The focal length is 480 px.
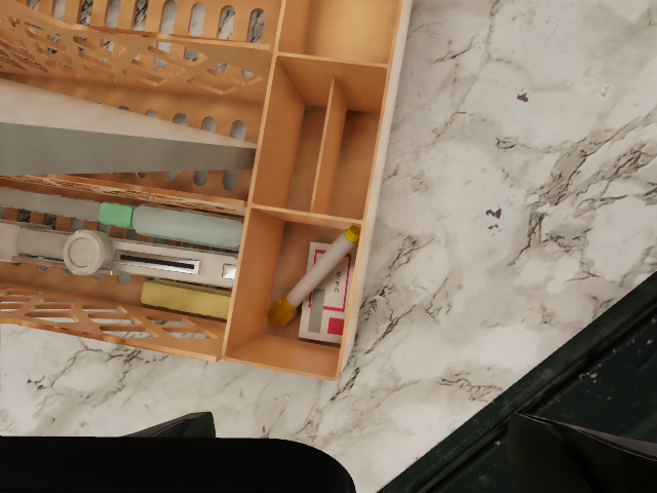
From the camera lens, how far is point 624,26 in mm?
309

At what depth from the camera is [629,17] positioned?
30.8 cm

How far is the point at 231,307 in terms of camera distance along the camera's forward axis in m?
0.246

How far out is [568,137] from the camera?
312mm

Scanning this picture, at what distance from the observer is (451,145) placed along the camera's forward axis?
0.322 metres

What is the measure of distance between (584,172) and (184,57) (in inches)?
11.35

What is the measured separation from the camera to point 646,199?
11.98 inches

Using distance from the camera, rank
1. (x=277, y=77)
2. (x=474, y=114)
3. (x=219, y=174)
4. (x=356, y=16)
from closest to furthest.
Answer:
(x=277, y=77) < (x=356, y=16) < (x=474, y=114) < (x=219, y=174)

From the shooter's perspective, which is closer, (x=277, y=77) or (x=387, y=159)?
(x=277, y=77)

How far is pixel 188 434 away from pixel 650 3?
1.203ft

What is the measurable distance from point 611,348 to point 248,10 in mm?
336

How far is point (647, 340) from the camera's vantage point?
30.4 centimetres

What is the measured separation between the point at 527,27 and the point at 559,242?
144 mm

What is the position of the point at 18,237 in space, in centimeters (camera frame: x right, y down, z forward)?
(-20.8, -0.6, 32.2)

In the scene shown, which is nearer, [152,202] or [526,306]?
[526,306]

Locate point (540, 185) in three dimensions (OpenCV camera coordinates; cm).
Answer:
(13.9, -4.0, 31.4)

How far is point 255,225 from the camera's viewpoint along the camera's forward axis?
25.8cm
